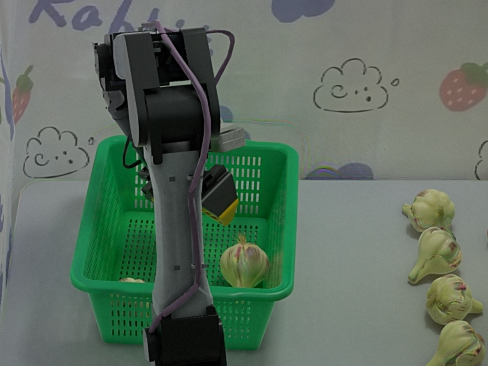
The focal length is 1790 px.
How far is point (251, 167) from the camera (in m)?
2.42
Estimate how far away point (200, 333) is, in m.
2.00
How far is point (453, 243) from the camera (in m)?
2.33
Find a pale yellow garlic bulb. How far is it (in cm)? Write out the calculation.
Location: (251, 258)
Edges: (225, 250), (262, 280)
Apparent size = √((262 - 225)² + (280 - 250)²) = 48 px
Actual size ≈ 6.0 cm
Distance from the camera = focal length × actual size / apparent size = 1790 × 6.0 / 48 = 223.8 cm
